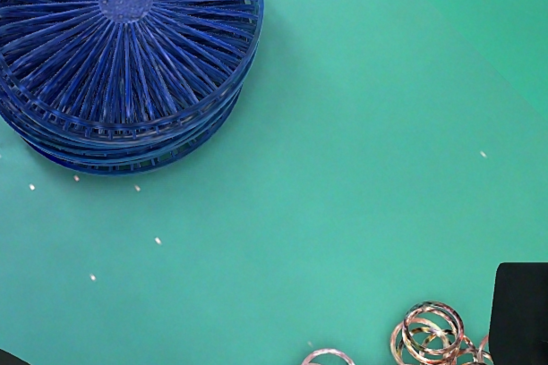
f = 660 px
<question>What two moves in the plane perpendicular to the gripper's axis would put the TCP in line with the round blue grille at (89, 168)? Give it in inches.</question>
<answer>3.1 in left, 1.6 in down.</answer>
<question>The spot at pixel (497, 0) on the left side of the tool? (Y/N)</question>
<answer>N.</answer>
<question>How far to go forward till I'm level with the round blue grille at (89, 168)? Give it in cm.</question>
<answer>26.6 cm.</answer>
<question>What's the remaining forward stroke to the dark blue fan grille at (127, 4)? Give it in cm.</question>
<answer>27.5 cm.</answer>
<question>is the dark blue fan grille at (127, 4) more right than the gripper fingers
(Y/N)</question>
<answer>N.</answer>
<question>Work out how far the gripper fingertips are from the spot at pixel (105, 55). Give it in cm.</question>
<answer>26.7 cm.</answer>
